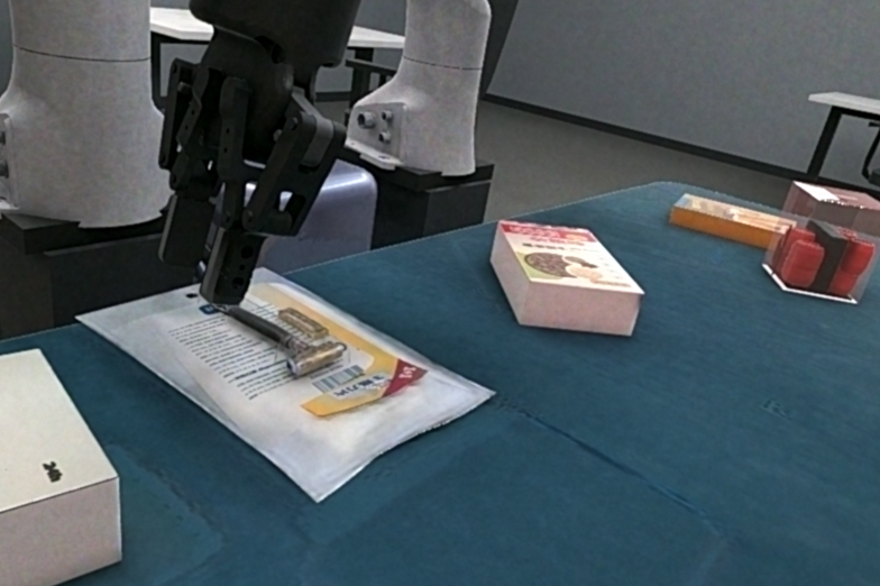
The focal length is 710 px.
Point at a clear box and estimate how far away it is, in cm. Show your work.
Position in the image: (825, 264)
Edges: (809, 294), (848, 190)
Span in the image = sqrt((848 - 809)^2 + (294 - 190)^2) = 111 px
Actual span: about 12.7 cm
Depth = focal length * actual span / span in the image = 710 * 12.7 / 111 = 81.2 cm
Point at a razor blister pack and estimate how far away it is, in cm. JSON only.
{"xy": [303, 339], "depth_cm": 48.3}
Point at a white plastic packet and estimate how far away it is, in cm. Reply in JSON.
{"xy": [154, 330], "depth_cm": 49.8}
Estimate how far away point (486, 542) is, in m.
0.364
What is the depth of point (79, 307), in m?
0.644
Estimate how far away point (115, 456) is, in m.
0.383
